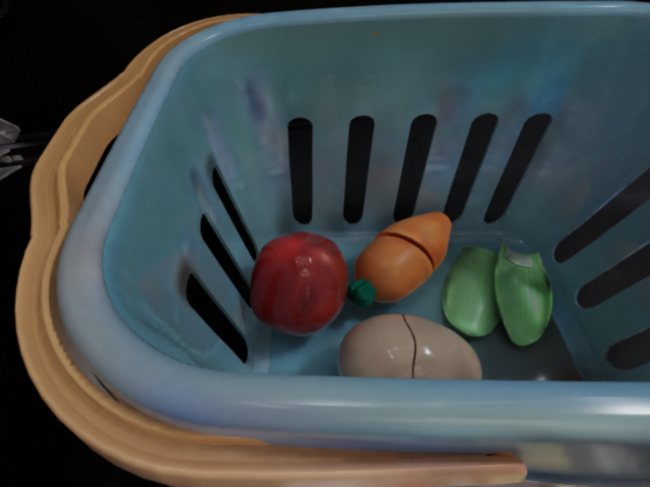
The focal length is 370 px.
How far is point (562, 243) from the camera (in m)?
0.24
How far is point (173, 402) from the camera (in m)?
0.07
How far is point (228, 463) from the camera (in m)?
0.07
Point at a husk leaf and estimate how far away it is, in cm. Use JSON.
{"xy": [519, 277], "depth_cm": 22.2}
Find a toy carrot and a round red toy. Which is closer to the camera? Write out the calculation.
Toy carrot: pixel (381, 269), depth: about 19.4 cm
Round red toy: pixel (296, 275), depth: about 17.2 cm
Compare the depths: 17.2 < 19.4
Closer to the camera: round red toy
